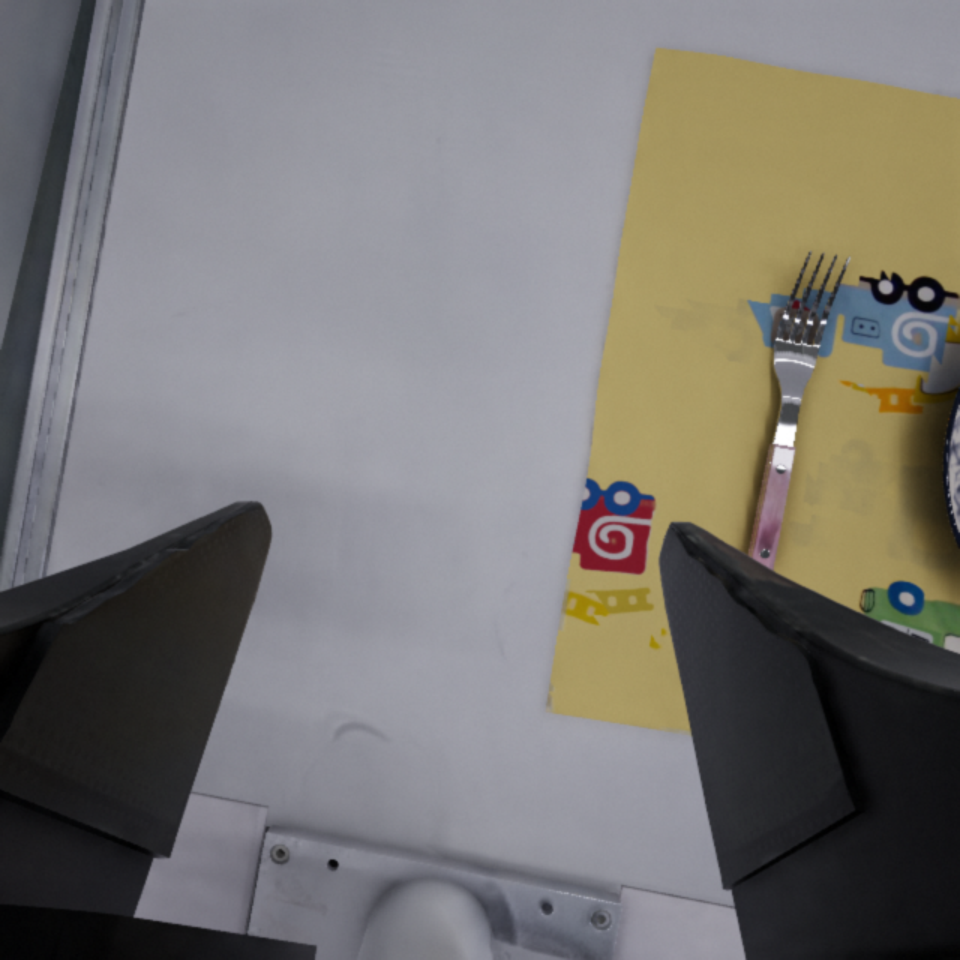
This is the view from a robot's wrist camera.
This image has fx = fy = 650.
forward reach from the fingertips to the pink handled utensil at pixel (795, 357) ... 191 millimetres
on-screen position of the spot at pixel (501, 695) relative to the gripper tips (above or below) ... Below
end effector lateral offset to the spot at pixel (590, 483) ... Right 59 millimetres
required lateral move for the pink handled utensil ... Right
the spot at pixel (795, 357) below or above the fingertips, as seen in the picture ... Above
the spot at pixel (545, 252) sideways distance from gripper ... Right 30 millimetres
